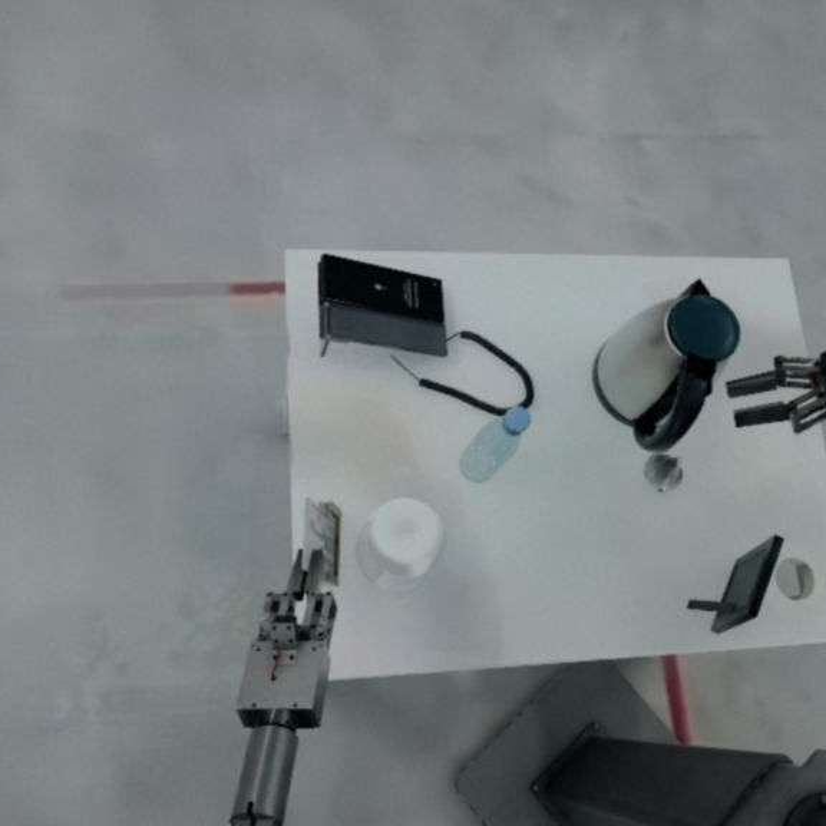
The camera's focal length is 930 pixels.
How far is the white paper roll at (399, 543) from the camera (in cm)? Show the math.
True size ≈ 10.4 cm
Edges: (370, 514), (430, 574)
Apparent size = √((430 − 370)² + (574 − 514)²) = 85 px
Depth = focal length × true size ÷ apparent size = 930 × 10.4 ÷ 85 = 113.8 cm
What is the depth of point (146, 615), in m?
1.891
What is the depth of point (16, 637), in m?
1.833
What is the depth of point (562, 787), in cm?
178.6
